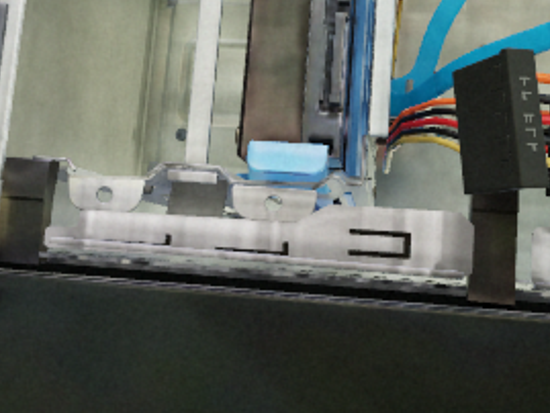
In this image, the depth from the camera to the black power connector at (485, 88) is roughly 130mm.
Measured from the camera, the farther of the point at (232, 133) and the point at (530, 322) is the point at (232, 133).
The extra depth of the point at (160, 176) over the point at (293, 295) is 24mm.
